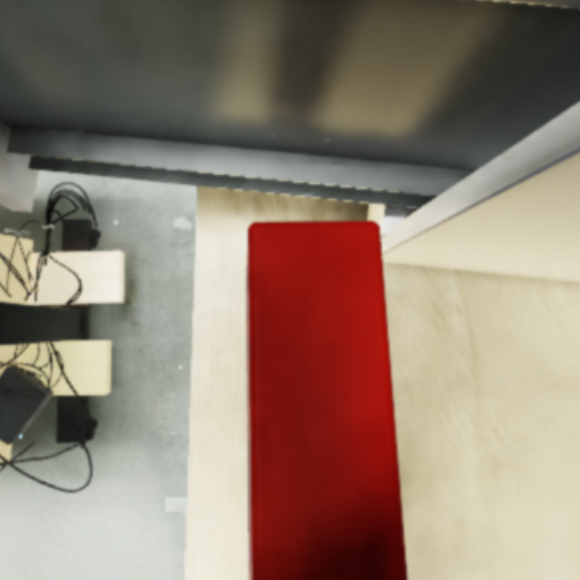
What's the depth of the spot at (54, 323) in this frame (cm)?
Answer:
Roughly 93.7 cm.
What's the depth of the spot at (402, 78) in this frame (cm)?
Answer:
Roughly 16.9 cm.
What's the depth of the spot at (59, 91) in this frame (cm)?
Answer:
Roughly 18.8 cm.
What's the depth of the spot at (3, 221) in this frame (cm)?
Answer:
Roughly 114.7 cm.
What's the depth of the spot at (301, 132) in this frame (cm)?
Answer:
Roughly 21.8 cm.
